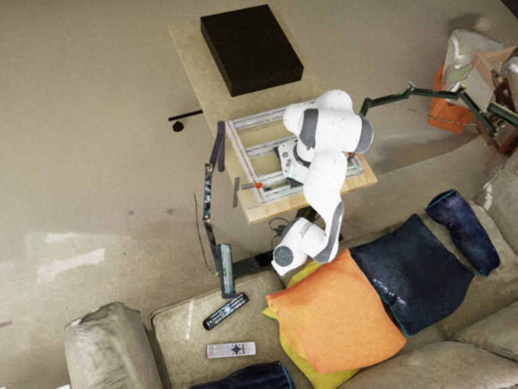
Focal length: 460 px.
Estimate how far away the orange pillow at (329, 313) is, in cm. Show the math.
Physical span ≈ 39.7 cm
Edges: (307, 275), (361, 367)
Span in the image = √((361 - 307)² + (367 - 275)²) = 107 px
Distance from the camera = focal length × physical span / span in the image = 460 × 39.7 / 107 = 170.7 cm
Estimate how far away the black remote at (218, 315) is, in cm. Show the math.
Physical span ≈ 21.6 cm
Edges: (203, 327), (246, 295)
Span in the image = √((246 - 203)² + (327 - 295)²) = 54 px
Distance from the camera = focal length × physical span / span in the image = 460 × 21.6 / 54 = 184.0 cm
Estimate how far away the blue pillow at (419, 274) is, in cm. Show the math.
Physical span ≈ 41.3 cm
Edges: (390, 232), (448, 315)
Span in the image = √((448 - 390)² + (315 - 232)²) = 101 px
Distance from the camera = focal length × physical span / span in the image = 460 × 41.3 / 101 = 188.1 cm
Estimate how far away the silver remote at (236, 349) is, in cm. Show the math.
Physical span ≈ 19.7 cm
Edges: (205, 352), (255, 348)
Span in the image = √((255 - 205)² + (352 - 348)²) = 50 px
Distance from the camera = focal length × physical span / span in the image = 460 × 19.7 / 50 = 181.2 cm
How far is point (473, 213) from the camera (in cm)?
213.9
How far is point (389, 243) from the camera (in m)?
1.984
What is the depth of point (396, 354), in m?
1.884
